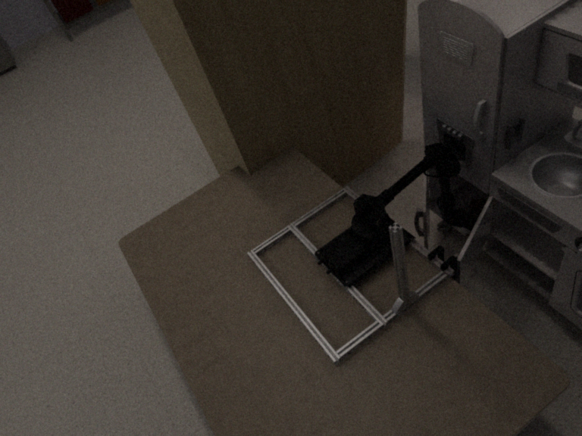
**Question:** Is the spot at pixel [234, 176] more than 1.3 m from where the picture was taken?
**Answer:** Yes.

**Question:** Which is the more distant of the low fridge door at [426, 213] and the spot at pixel [527, 11]?
**Answer:** low fridge door at [426, 213]

**Question:** Give me the range from the camera to the toy fridge at [453, 122]. Answer in meters. Number only.
**Answer:** 1.26

